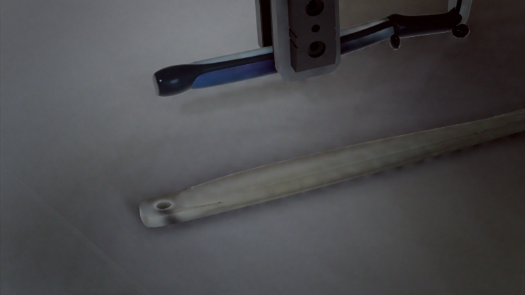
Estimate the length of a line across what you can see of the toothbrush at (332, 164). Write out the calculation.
Physical size ~ 1.1 cm
Opposite edges: (329, 150), (337, 182)
Size in the image = sqrt((337 - 329)**2 + (182 - 150)**2) = 33 px
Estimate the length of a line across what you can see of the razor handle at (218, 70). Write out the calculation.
Physical size ~ 4.2 cm
Opposite edges: (153, 85), (272, 59)
Size in the image = sqrt((272 - 153)**2 + (85 - 59)**2) = 122 px
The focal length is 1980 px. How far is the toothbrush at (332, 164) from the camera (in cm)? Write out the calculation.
Distance from the camera = focal length * physical size / size in the image = 1980 * 1.1 / 33 = 66.0 cm
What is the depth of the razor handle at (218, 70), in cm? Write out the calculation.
Distance from the camera = focal length * physical size / size in the image = 1980 * 4.2 / 122 = 68.2 cm
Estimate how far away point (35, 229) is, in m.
0.631
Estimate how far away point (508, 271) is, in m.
0.596
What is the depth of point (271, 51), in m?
0.673
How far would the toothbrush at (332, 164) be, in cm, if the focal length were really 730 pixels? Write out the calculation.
Distance from the camera = focal length * physical size / size in the image = 730 * 1.1 / 33 = 24.3 cm
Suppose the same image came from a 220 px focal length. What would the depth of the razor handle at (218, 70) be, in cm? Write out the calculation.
Distance from the camera = focal length * physical size / size in the image = 220 * 4.2 / 122 = 7.6 cm
